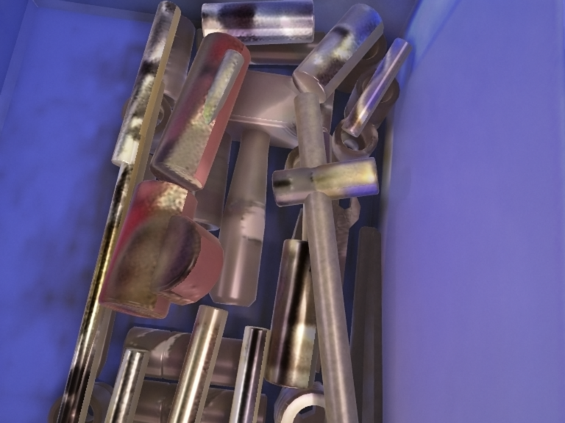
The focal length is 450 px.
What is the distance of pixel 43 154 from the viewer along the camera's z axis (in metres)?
0.256

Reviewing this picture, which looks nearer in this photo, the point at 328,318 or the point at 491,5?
the point at 491,5

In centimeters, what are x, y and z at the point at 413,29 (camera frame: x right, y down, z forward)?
(6.9, -9.6, 23.7)

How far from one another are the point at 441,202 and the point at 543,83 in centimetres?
6.3

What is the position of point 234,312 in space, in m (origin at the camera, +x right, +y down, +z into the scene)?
(-0.026, 0.055, 0.242)

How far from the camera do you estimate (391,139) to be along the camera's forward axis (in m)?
0.250

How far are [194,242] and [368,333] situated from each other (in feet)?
0.346

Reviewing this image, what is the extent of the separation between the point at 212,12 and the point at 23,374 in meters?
0.211

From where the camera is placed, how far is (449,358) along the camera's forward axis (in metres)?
0.143

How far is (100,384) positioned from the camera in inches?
8.77

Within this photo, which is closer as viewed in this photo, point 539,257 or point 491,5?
point 539,257

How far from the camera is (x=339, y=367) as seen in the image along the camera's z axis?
0.178 metres

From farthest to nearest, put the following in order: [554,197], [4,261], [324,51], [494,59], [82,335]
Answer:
[4,261], [324,51], [82,335], [494,59], [554,197]

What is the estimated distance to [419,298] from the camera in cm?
17.5

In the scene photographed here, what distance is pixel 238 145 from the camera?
26.4 centimetres

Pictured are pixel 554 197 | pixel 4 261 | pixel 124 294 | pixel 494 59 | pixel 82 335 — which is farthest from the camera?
pixel 4 261

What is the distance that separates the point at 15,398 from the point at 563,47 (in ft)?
0.884

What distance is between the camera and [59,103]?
0.263 m

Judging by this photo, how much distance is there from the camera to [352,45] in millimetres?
223

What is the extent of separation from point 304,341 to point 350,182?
74 mm

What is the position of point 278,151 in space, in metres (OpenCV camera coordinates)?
(-0.002, -0.036, 0.265)

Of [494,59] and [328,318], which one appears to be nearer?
[494,59]

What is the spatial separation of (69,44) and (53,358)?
183 mm
